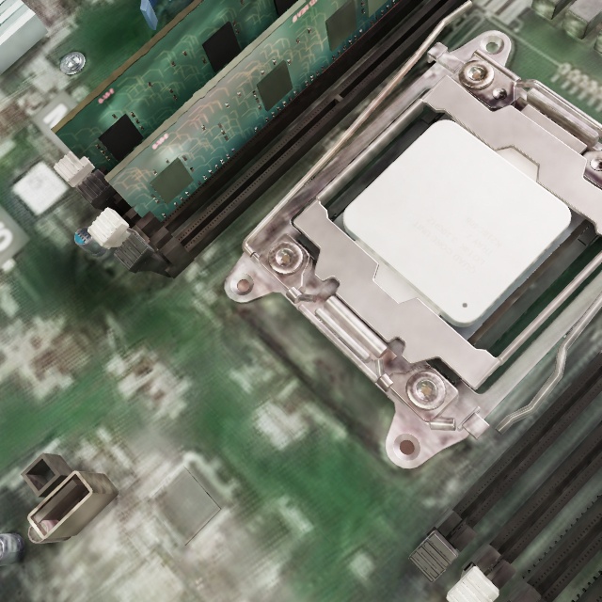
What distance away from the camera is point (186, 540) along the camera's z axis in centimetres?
15.0

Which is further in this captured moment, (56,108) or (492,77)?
(56,108)

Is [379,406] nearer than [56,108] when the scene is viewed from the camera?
Yes

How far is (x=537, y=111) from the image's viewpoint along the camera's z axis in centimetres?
16.2

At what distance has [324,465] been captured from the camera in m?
0.151

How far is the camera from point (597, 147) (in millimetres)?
162

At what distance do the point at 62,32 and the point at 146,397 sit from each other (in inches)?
4.73

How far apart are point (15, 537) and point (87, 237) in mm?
75

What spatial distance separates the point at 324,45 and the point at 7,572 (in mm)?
153

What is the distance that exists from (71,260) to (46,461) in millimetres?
55

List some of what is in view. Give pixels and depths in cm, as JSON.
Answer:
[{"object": "silver cpu", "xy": [453, 257], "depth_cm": 15.3}, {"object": "green ram stick", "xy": [143, 184], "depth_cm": 15.5}]

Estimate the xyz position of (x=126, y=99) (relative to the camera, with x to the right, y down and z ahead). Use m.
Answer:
(-0.043, -0.050, 0.160)

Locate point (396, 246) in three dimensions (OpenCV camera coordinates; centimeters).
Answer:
(2.3, -1.3, 15.6)

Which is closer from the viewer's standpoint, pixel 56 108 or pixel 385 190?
pixel 385 190

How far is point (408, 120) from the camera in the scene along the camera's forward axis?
6.59 inches

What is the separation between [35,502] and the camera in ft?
0.523

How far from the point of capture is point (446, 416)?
148 mm

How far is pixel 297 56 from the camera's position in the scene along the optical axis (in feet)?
0.539
